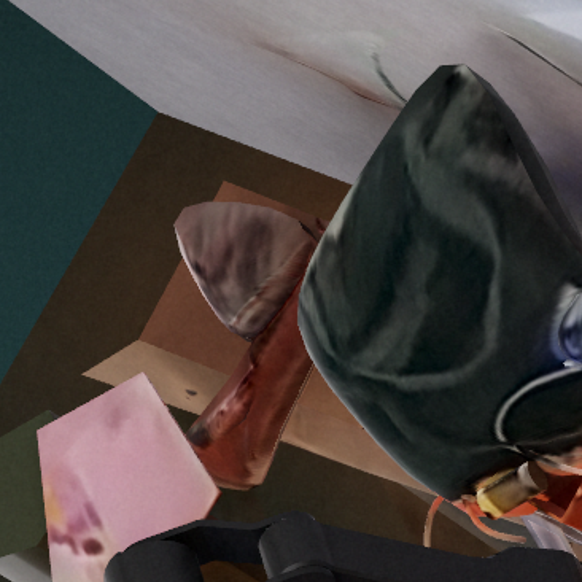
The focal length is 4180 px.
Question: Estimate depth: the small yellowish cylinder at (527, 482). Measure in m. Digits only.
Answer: 2.89

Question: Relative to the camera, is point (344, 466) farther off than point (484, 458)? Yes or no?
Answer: yes

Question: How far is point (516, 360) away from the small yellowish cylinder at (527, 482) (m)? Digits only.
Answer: 0.09

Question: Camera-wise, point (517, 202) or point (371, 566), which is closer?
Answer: point (371, 566)

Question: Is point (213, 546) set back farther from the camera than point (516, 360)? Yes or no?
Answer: no

